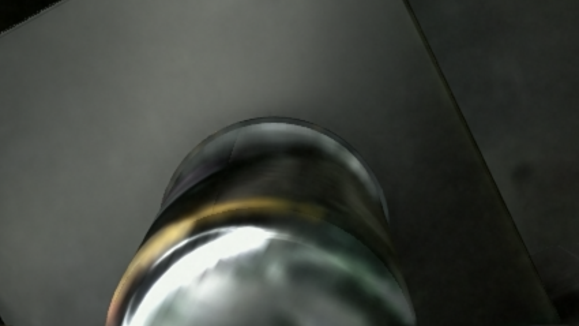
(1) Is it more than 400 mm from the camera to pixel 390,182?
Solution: no
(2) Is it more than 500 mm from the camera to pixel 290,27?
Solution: no
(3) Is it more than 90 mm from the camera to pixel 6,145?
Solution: yes
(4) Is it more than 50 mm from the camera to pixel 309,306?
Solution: yes
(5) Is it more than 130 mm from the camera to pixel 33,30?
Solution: yes
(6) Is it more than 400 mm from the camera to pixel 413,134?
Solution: no
